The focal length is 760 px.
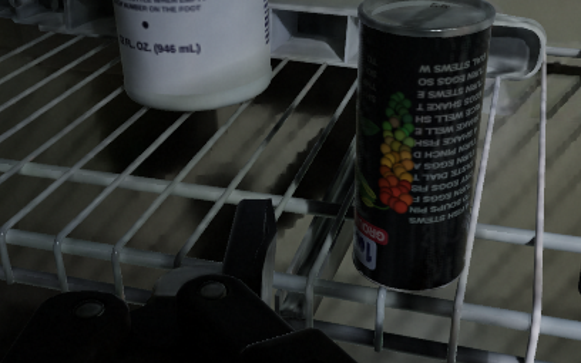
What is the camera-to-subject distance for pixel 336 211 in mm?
308

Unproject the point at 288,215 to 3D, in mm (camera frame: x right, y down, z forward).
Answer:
(-2, 29, 649)

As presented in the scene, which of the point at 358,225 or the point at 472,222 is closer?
the point at 358,225

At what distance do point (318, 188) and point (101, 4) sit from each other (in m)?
0.22

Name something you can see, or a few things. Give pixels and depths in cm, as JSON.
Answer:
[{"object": "plastic strip", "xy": [67, 3], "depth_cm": 51.7}, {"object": "black can", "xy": [406, 32], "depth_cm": 20.9}]

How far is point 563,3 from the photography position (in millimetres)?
508

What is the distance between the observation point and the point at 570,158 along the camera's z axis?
0.56 metres

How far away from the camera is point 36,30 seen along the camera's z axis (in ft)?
2.08

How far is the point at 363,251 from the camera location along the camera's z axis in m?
0.26

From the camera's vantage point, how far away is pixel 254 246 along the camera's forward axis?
138mm

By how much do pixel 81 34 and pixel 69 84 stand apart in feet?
0.46

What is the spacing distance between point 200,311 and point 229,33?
278 mm

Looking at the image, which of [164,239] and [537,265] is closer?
[537,265]

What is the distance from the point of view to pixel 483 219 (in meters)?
0.60

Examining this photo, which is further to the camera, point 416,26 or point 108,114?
point 108,114

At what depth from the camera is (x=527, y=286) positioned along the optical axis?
61.5 centimetres

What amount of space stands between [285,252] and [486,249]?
6.78 inches

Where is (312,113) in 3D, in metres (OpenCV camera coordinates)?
(0.017, -0.054, 0.598)
